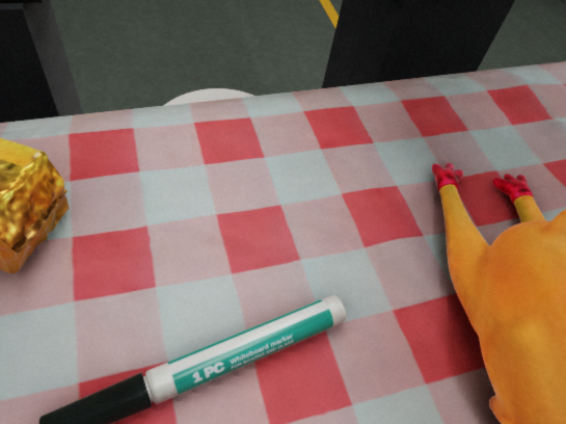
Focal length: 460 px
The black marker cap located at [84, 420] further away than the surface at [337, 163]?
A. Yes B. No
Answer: B.
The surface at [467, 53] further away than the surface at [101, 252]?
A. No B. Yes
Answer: B.
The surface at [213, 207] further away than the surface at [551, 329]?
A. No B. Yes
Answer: B.
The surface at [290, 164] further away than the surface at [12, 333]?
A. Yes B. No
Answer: A.
